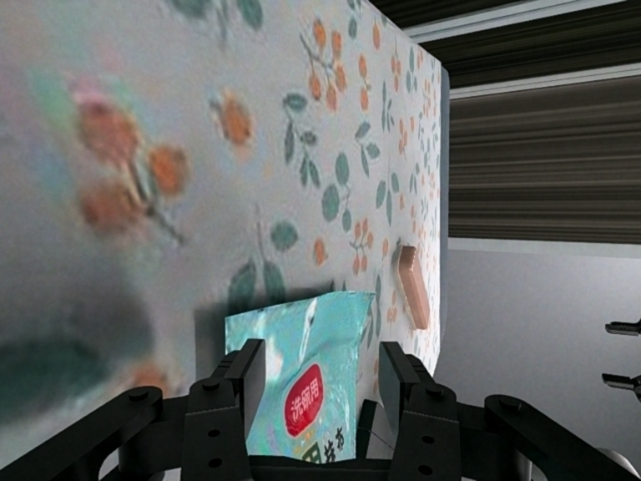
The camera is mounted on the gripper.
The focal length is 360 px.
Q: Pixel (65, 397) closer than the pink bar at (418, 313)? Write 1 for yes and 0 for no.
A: 1
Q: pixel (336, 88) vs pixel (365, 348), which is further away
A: Pixel (365, 348) is deeper.
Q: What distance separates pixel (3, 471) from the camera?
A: Close to 68 mm.
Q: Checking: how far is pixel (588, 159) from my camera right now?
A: Roughly 1477 mm.
